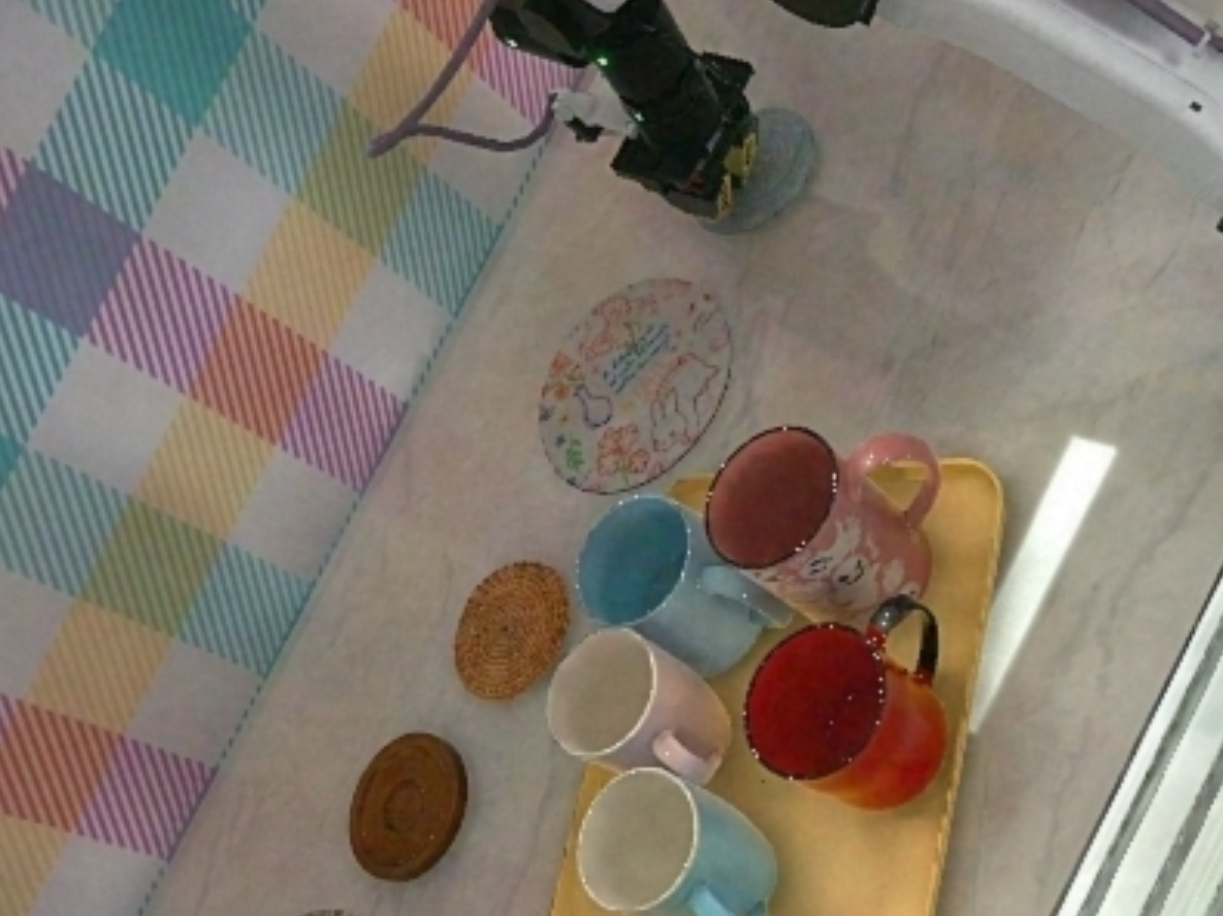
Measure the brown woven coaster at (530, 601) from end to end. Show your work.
Real span ≈ 10.7 cm
Edge pixels: (484, 699), (538, 563)
Span in the image = √((538 - 484)² + (699 - 563)²) = 146 px
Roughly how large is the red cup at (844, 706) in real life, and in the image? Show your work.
Real span ≈ 11.0 cm
Edge pixels: (743, 717), (937, 697)
Span in the image = √((937 - 743)² + (717 - 697)²) = 195 px
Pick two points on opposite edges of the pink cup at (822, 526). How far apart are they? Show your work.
Real span ≈ 13.9 cm
Edge pixels: (703, 514), (928, 538)
Span in the image = √((928 - 703)² + (538 - 514)²) = 226 px
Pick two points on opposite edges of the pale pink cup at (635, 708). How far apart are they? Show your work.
Real span ≈ 11.6 cm
Edge pixels: (557, 669), (726, 754)
Span in the image = √((726 - 557)² + (754 - 669)²) = 189 px
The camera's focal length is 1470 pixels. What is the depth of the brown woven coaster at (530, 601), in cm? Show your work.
Distance = focal length · real span / span in the image = 1470 · 10.7 / 146 = 107.7 cm
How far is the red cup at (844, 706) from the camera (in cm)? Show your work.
Distance = focal length · real span / span in the image = 1470 · 11.0 / 195 = 82.9 cm
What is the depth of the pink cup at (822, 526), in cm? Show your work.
Distance = focal length · real span / span in the image = 1470 · 13.9 / 226 = 90.4 cm
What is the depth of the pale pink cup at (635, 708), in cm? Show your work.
Distance = focal length · real span / span in the image = 1470 · 11.6 / 189 = 90.2 cm
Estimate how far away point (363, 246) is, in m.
1.194
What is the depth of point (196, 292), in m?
1.109
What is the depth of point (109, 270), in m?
1.060
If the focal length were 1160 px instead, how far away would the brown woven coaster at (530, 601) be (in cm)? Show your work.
Distance = focal length · real span / span in the image = 1160 · 10.7 / 146 = 85.0 cm
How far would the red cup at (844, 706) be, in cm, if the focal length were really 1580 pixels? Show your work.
Distance = focal length · real span / span in the image = 1580 · 11.0 / 195 = 89.1 cm
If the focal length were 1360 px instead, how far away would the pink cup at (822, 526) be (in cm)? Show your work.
Distance = focal length · real span / span in the image = 1360 · 13.9 / 226 = 83.6 cm
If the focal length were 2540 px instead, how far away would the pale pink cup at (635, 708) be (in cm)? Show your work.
Distance = focal length · real span / span in the image = 2540 · 11.6 / 189 = 155.9 cm
